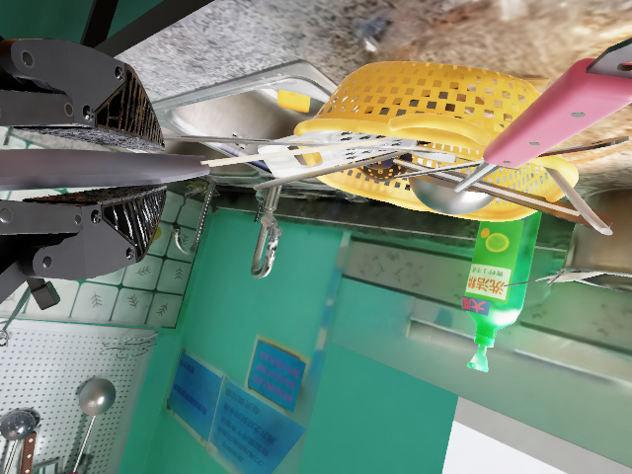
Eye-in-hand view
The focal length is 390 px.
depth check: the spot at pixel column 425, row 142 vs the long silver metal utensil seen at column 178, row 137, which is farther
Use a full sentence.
Of the two, the spot at pixel column 425, row 142 and the long silver metal utensil seen at column 178, row 137, the farther is the spot at pixel column 425, row 142.
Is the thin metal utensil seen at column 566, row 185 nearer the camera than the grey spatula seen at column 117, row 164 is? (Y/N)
N
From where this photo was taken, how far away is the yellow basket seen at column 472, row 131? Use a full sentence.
The yellow basket seen at column 472, row 131 sits 24.4 centimetres from the camera.
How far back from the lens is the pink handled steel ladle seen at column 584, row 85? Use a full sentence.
The pink handled steel ladle seen at column 584, row 85 appears at a camera distance of 12.2 centimetres.
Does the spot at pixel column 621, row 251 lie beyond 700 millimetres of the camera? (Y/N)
N
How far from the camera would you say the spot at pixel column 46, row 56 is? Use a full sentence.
In camera coordinates, the spot at pixel column 46, row 56 has a depth of 10.2 centimetres.
